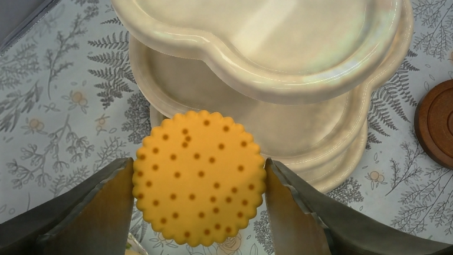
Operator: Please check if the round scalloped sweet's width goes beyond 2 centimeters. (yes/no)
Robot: yes
